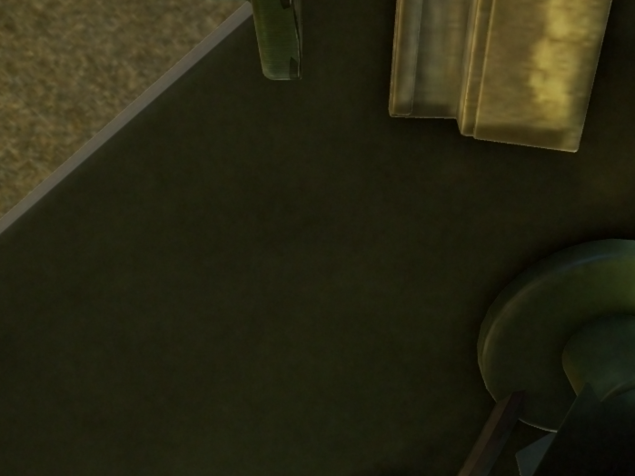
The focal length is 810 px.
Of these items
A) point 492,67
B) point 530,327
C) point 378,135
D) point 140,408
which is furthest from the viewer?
point 140,408

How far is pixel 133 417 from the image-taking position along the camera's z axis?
0.865ft

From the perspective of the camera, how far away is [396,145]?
0.206 metres

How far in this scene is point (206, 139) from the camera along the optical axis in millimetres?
205

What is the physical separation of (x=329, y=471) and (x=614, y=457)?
112 millimetres

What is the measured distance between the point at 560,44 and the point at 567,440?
0.099 metres

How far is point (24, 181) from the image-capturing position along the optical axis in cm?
110.8

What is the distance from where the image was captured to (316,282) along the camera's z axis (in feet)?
0.760

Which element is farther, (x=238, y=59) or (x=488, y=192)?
(x=488, y=192)

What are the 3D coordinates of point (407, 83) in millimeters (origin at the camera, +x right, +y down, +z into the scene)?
(21, -36, 186)

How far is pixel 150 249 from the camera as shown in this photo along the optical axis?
225 millimetres

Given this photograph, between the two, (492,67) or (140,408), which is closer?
(492,67)

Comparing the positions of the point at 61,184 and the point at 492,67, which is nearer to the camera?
the point at 492,67

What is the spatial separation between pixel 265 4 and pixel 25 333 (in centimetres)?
15.9

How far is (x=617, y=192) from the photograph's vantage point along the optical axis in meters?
0.214

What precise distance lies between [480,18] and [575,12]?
0.020m

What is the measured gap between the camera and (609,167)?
0.209 m

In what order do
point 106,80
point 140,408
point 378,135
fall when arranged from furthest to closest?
point 106,80 → point 140,408 → point 378,135

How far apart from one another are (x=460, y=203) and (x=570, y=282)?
0.122ft

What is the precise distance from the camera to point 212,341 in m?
0.245

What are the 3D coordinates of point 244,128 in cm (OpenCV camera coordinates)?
(-1.8, -2.7, 20.4)

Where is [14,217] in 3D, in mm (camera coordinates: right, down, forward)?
(-83, -6, 226)

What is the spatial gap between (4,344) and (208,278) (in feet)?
0.221
